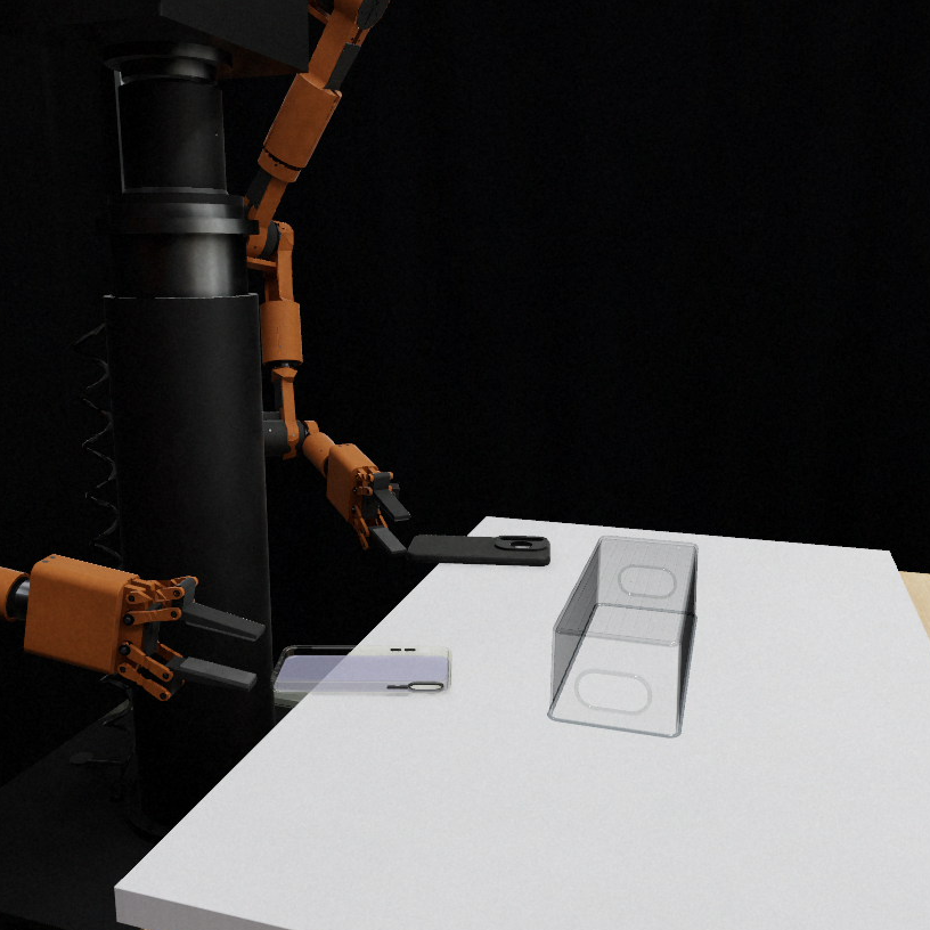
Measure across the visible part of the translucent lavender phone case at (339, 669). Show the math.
True span ~ 15.2 cm
Opposite edges: (273, 669), (451, 669)
Span in the image = 451 - 273 = 178 px
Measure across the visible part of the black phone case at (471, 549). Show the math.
True span ~ 16.6 cm
Opposite edges: (408, 549), (550, 551)
Span in the image = sqrt((550 - 408)**2 + (551 - 549)**2) = 142 px
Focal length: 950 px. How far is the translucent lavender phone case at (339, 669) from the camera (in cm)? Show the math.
Distance from the camera = focal length * true span / span in the image = 950 * 15.2 / 178 = 81.1 cm
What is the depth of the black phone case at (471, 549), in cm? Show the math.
Distance from the camera = focal length * true span / span in the image = 950 * 16.6 / 142 = 111.1 cm
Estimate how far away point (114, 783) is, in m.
1.142
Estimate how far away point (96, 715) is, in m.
2.124
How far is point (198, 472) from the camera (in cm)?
95.5
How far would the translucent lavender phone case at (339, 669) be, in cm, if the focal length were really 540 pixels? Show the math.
Distance from the camera = focal length * true span / span in the image = 540 * 15.2 / 178 = 46.1 cm
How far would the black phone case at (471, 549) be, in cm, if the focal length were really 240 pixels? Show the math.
Distance from the camera = focal length * true span / span in the image = 240 * 16.6 / 142 = 28.1 cm
